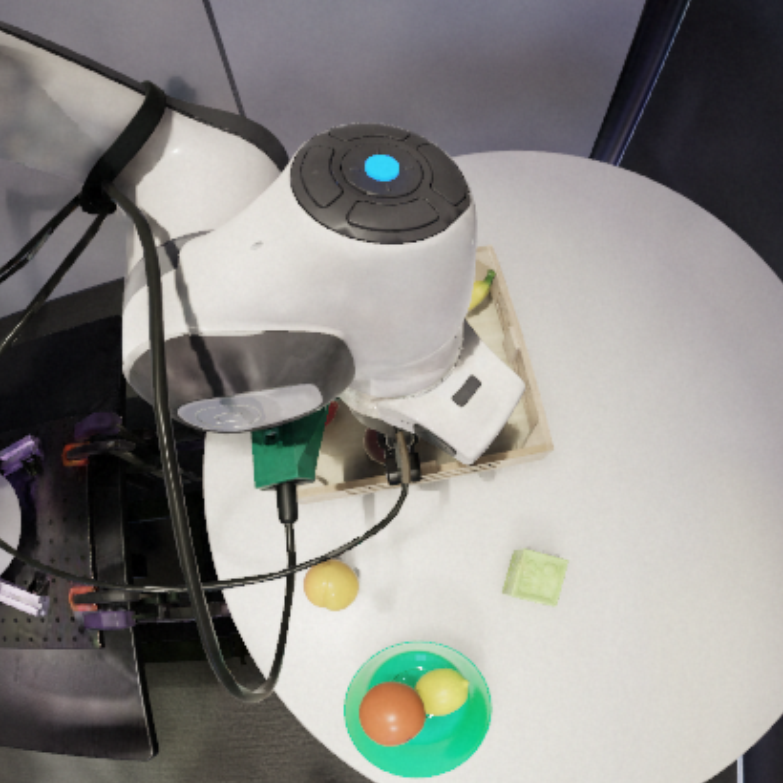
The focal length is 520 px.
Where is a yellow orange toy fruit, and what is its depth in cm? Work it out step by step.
Position in the image: (338, 594)
Opposite edges: (304, 585), (358, 585)
Apparent span = 358 − 304 = 54 px
Actual span ≈ 5.9 cm
Distance from the camera = focal length × actual span ÷ apparent span = 520 × 5.9 ÷ 54 = 56.8 cm
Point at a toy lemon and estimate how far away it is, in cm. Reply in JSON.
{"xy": [444, 699], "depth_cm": 49.0}
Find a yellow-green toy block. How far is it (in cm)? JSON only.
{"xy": [535, 573], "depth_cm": 52.6}
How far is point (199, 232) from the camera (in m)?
0.210
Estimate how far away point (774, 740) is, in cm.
93.5
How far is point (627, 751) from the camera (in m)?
0.507
